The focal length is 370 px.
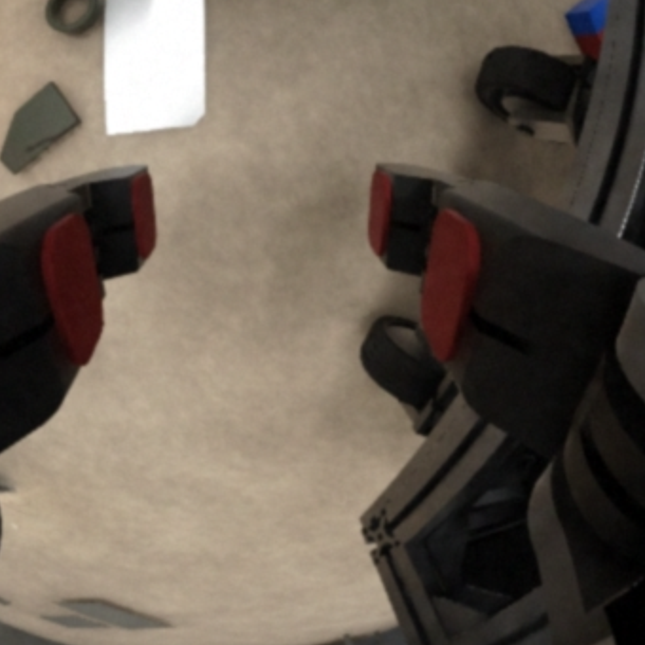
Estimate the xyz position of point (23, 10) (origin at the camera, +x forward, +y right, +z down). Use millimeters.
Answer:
(169, -283, -295)

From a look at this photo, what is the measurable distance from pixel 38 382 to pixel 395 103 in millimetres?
397

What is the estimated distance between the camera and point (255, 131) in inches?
12.39

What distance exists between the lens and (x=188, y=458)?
50.9 centimetres

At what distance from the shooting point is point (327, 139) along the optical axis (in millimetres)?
339

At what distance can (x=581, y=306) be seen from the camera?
0.172 ft

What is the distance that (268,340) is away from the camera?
0.44m

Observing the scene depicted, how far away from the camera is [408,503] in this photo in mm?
251

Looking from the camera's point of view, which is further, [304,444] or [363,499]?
[363,499]

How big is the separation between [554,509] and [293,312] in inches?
15.44

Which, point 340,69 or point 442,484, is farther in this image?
point 340,69

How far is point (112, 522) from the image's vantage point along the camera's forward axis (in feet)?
1.84

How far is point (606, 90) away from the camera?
0.15 metres

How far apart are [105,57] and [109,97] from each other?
0.136 feet

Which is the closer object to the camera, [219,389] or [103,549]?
[219,389]

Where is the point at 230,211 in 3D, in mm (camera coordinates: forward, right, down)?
(348, -92, -111)

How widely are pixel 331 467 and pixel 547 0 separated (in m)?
0.82

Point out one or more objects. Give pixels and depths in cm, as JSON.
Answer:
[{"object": "olive-green five-sided block", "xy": [52, 110], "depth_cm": 23.0}, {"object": "thin flat plate", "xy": [158, 55], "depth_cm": 24.6}]
